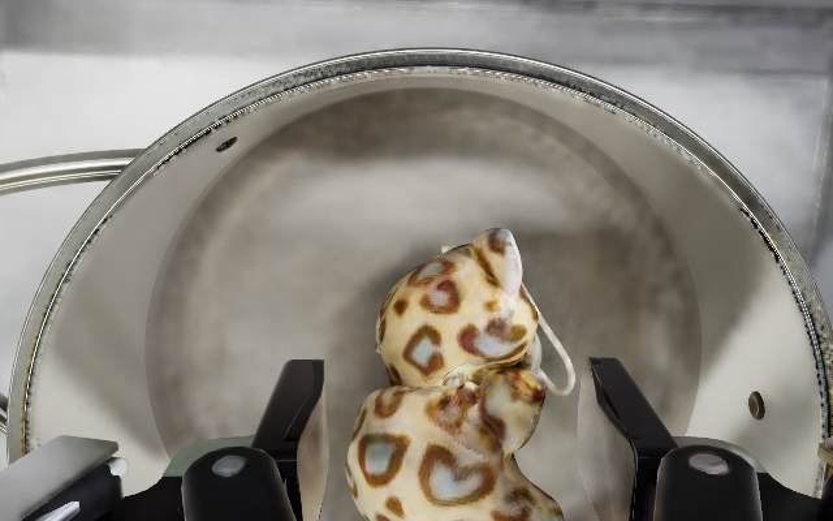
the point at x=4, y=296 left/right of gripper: left
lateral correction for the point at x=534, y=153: right
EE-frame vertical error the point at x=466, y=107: up by 0.052 m
